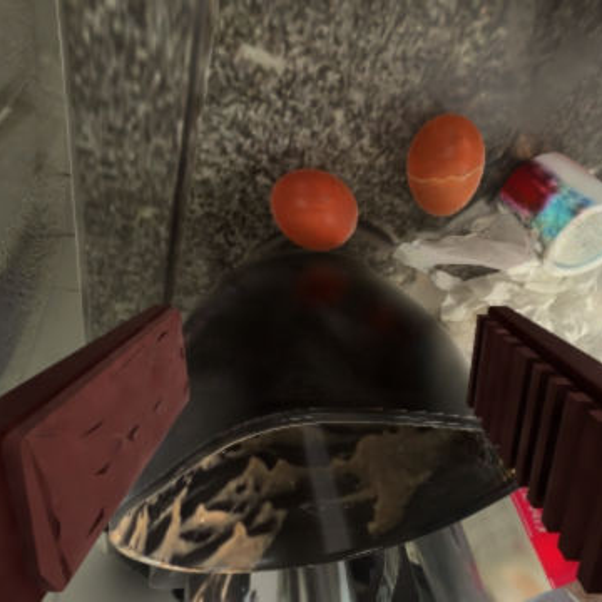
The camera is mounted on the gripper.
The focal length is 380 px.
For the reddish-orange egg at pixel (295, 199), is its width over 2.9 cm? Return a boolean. true
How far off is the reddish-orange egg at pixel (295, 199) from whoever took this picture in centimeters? 20.8 cm
